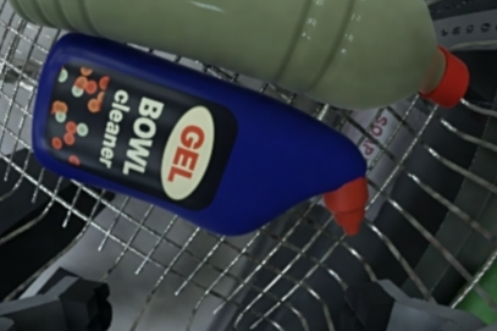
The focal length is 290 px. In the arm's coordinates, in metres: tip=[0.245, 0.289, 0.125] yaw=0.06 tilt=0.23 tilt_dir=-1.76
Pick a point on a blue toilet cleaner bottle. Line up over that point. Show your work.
Blue toilet cleaner bottle: at (221, 153)
Spot straight below the gripper: (234, 215)
Offset right in the picture ~ -0.007 m
Offset up in the picture ~ 0.034 m
Picture right, in the arm's axes = (cos(yaw), sin(yaw)) = (cos(0.06), sin(0.06)) = (0.998, 0.060)
Picture up, in the arm's axes = (-sin(yaw), cos(yaw)) = (-0.060, 0.998)
Move = offset right * picture right + offset up * picture up = -0.007 * (0.998, 0.060) + 0.034 * (-0.060, 0.998) = (-0.009, 0.034) m
Target = tip + move = (0.245, 0.289) + (-0.009, 0.034) = (0.236, 0.323) m
Length of the move = sqrt((-0.009)**2 + 0.034**2) = 0.035 m
Lined up before moving (within 0.02 m)? 0.035 >= 0.02, so no
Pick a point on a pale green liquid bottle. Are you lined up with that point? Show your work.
Pale green liquid bottle: at (304, 20)
Spot straight below the gripper: (234, 215)
Offset right in the picture ~ 0.025 m
Offset up in the picture ~ 0.092 m
Picture right, in the arm's axes = (cos(yaw), sin(yaw)) = (cos(0.06), sin(0.06)) = (0.998, 0.060)
Picture up, in the arm's axes = (-sin(yaw), cos(yaw)) = (-0.060, 0.998)
Move = offset right * picture right + offset up * picture up = 0.025 * (0.998, 0.060) + 0.092 * (-0.060, 0.998) = (0.019, 0.093) m
Target = tip + move = (0.245, 0.289) + (0.019, 0.093) = (0.264, 0.382) m
Length of the move = sqrt(0.019**2 + 0.093**2) = 0.095 m
Lined up (within 0.02 m)? 0.095 >= 0.02, so no
